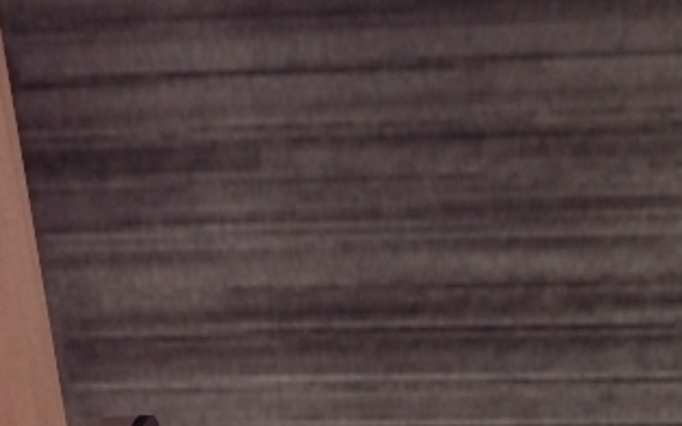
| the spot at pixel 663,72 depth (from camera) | 44.2 centimetres |
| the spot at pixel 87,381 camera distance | 51.5 centimetres |
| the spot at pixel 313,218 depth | 47.9 centimetres |
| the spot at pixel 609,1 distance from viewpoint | 43.9 centimetres |
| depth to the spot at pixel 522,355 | 48.0 centimetres |
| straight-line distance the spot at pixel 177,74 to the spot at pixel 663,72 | 21.3 centimetres |
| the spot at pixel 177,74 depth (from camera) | 47.4 centimetres |
